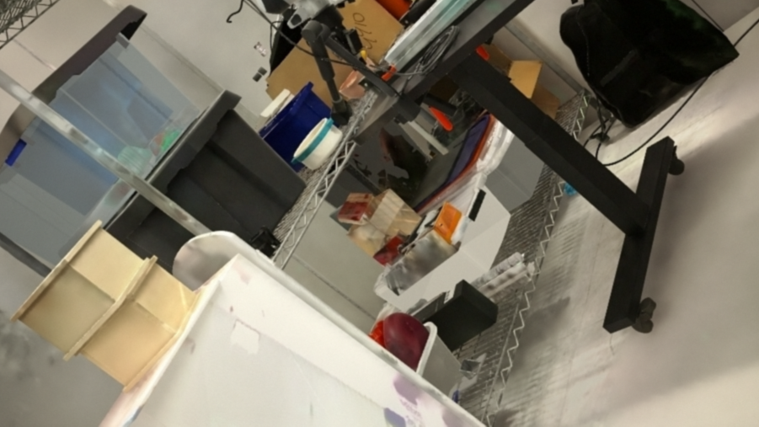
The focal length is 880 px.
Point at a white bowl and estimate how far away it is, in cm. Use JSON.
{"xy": [319, 152], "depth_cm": 210.4}
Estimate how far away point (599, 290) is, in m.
2.215
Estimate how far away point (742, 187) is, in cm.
200.4
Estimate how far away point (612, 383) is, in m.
1.902
